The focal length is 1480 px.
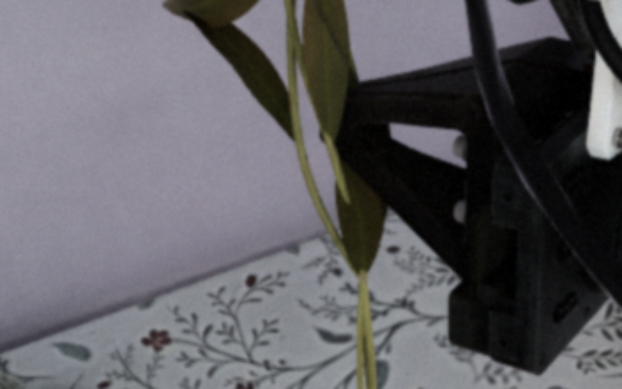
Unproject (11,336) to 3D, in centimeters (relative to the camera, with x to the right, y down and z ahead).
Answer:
(-20.7, 9.8, 102.2)

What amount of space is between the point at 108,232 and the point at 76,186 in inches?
2.11

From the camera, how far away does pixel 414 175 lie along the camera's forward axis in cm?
44.7

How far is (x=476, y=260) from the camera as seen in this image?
0.388 m

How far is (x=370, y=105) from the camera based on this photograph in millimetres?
441

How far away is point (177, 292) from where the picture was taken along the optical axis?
1.044m

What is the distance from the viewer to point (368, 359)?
51.0 centimetres

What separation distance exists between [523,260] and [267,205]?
26.12 inches

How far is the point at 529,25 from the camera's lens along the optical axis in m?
1.010

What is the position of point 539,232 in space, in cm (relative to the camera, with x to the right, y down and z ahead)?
(5.7, 0.9, 36.8)

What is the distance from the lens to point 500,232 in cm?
39.7

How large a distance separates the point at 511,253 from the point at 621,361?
60.3 centimetres

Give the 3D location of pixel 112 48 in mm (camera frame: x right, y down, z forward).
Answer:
(-117, -86, 878)

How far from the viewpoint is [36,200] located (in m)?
0.940

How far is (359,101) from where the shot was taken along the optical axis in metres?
0.444
